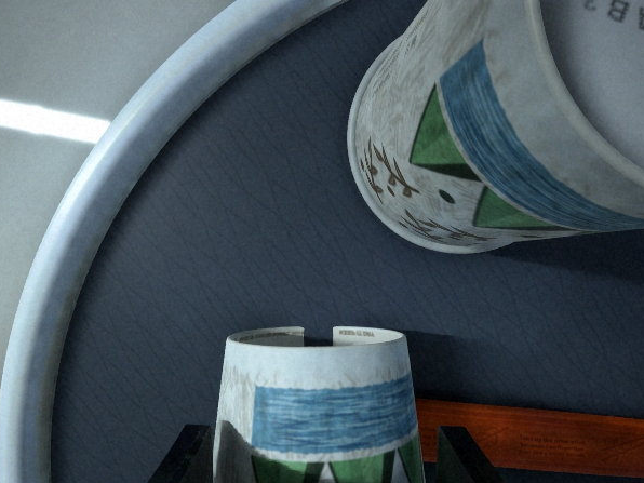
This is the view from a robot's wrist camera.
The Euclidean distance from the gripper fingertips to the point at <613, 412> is 5.0in.
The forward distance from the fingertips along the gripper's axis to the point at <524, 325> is 1.8in.
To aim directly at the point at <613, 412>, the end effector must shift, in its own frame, down.
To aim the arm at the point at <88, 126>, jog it 4.0in to the left and 4.1in up.
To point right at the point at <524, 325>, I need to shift 3.1in to the right and 0.9in up.
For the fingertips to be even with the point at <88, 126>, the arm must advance 2.8in.
